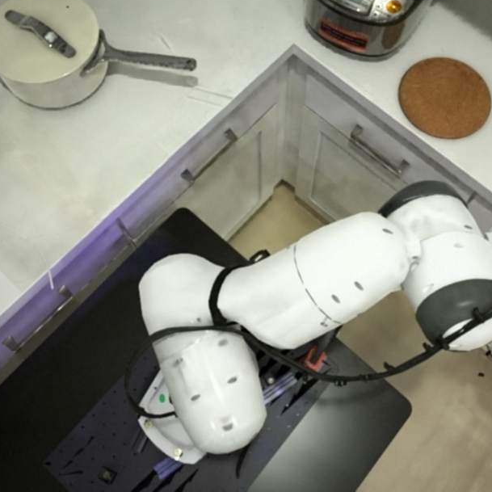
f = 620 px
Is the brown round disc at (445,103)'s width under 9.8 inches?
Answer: Yep.
